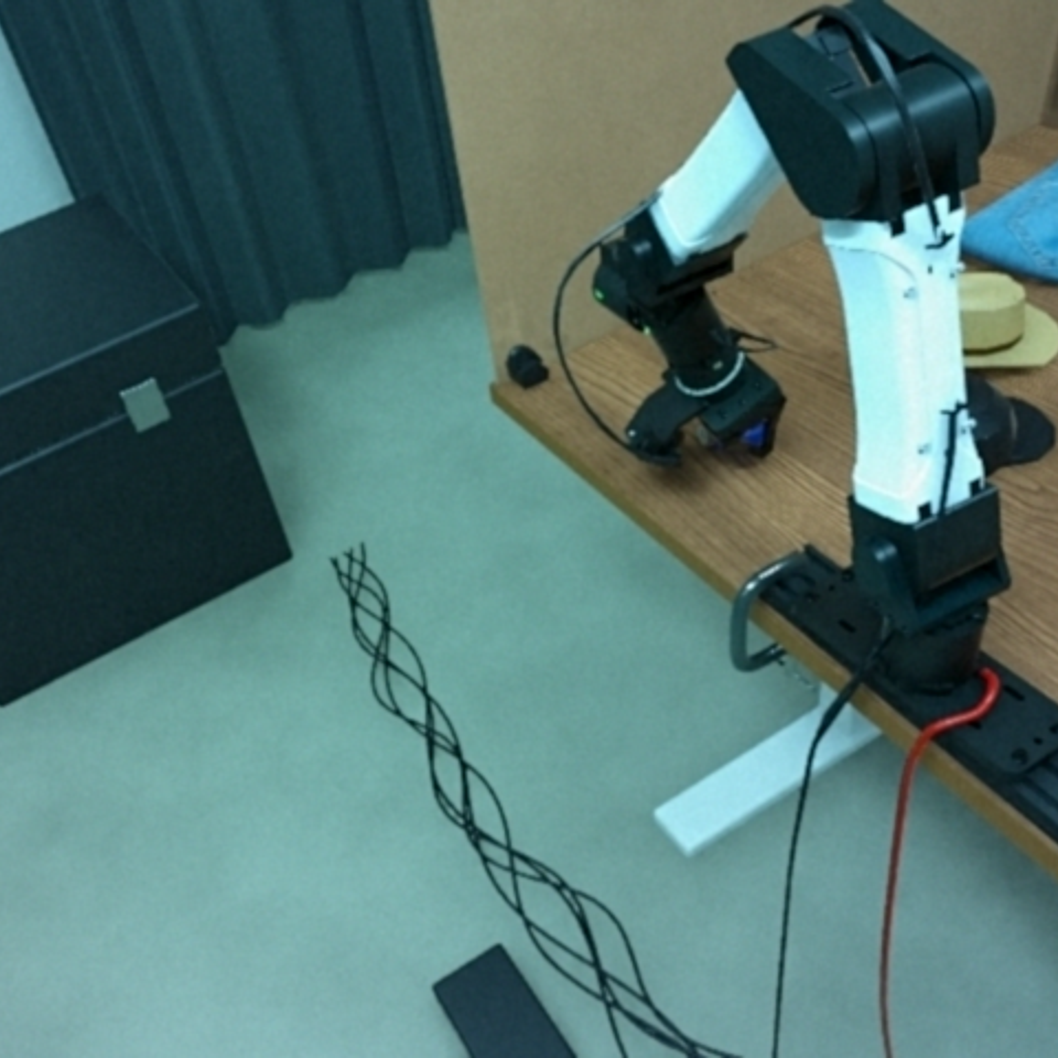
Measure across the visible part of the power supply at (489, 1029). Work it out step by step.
Real span ≈ 11.2 cm
Endpoints: (462, 1048), (537, 998)
Span in pixels = sqrt((537 - 462)^2 + (1048 - 998)^2) = 90 px
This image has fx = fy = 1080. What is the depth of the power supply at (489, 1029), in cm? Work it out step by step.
Depth = focal length * real span / span in pixels = 1080 * 11.2 / 90 = 134.4 cm
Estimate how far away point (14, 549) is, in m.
1.83
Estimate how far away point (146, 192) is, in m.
2.50
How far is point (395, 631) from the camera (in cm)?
193.9
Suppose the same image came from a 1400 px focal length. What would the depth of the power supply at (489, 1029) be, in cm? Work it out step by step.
Depth = focal length * real span / span in pixels = 1400 * 11.2 / 90 = 174.2 cm
